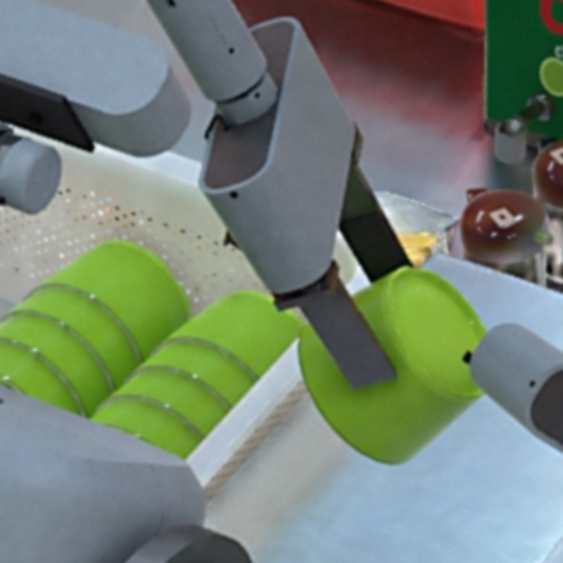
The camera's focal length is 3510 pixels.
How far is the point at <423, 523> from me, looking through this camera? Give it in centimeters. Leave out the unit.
230

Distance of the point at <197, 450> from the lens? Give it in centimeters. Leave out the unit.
226

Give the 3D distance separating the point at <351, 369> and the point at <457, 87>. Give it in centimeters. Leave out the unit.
77

